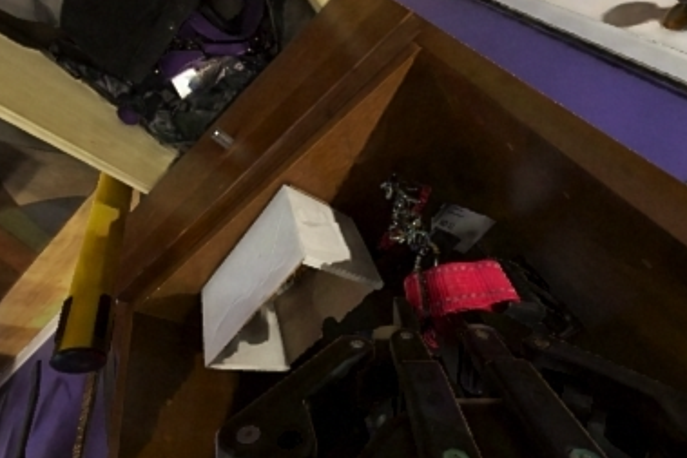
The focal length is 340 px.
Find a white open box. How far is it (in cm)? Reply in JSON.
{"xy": [241, 295], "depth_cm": 26.7}
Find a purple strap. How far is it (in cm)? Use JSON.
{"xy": [194, 46], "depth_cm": 44.1}
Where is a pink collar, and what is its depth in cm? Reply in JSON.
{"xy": [517, 285], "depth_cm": 14.7}
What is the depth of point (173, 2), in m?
0.39
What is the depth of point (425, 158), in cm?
30.1
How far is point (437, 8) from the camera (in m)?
0.91
